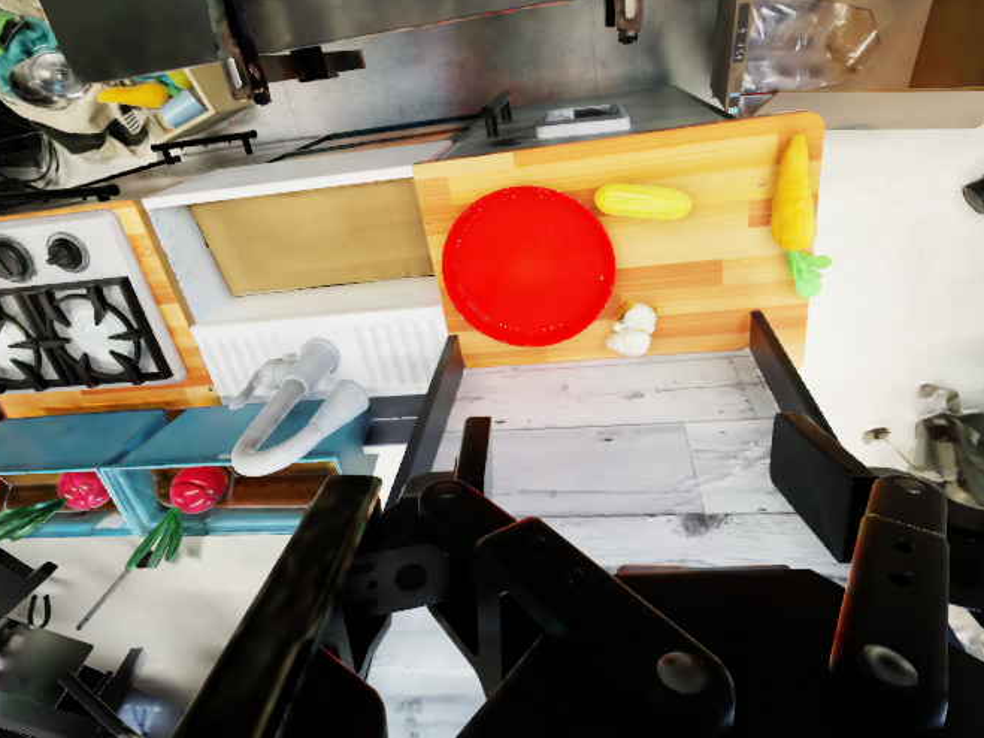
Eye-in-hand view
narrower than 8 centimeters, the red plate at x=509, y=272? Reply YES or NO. NO
